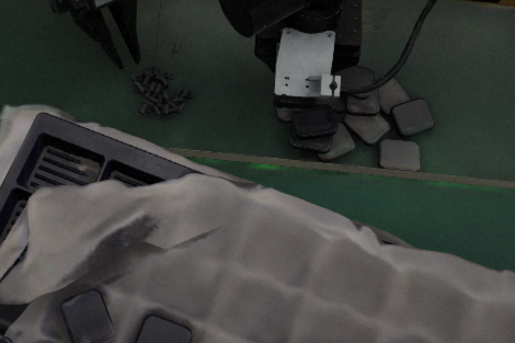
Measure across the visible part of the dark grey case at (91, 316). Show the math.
Physical size ≈ 3.8 cm
Endpoints: (65, 326), (108, 311)
Size in pixels = sqrt((108 - 65)^2 + (326 - 311)^2) = 46 px
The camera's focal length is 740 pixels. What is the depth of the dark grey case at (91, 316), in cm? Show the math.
Depth = focal length * physical size / size in pixels = 740 * 3.8 / 46 = 61.1 cm
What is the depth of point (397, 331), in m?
0.653
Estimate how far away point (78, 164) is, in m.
0.725
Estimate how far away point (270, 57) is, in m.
0.762
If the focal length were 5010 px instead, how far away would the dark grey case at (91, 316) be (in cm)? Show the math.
Depth = focal length * physical size / size in pixels = 5010 * 3.8 / 46 = 413.9 cm
